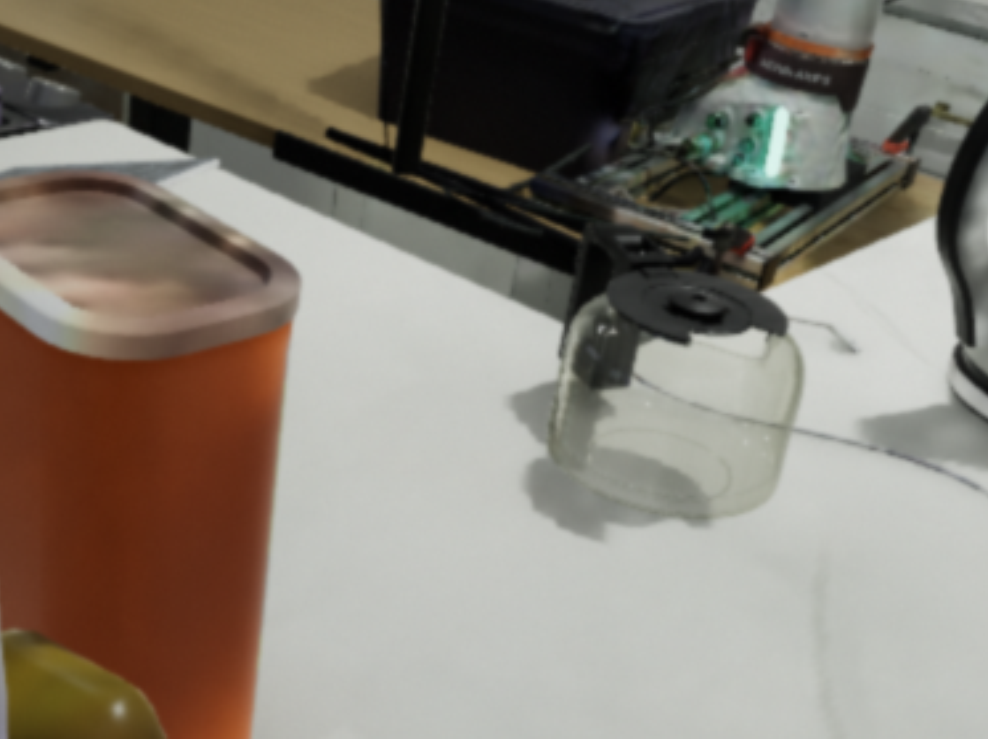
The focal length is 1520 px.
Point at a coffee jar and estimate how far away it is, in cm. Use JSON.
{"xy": [658, 427], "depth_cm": 74.8}
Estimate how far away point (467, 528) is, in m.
0.751
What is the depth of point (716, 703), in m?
0.651
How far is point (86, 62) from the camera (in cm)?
192.8
